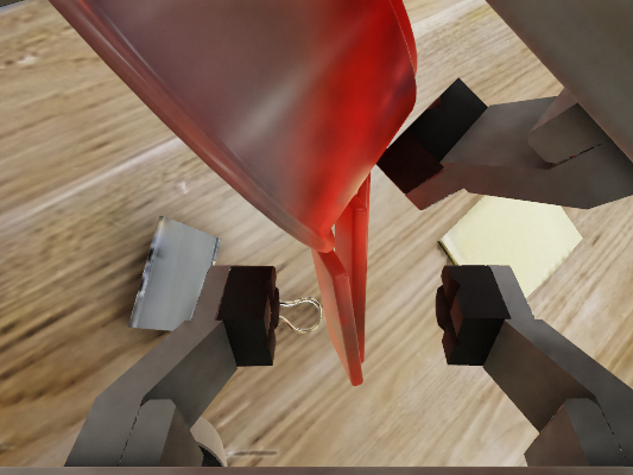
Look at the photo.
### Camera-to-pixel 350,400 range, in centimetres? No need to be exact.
About 23 centimeters from the camera.

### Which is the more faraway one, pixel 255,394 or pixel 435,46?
I'd go with pixel 435,46.

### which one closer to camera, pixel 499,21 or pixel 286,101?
Going with pixel 286,101.

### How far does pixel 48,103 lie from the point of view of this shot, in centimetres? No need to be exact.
Maybe 22 centimeters.

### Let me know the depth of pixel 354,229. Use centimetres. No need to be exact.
The depth is 8 centimeters.

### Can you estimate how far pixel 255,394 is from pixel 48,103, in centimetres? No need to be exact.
It's about 19 centimeters.

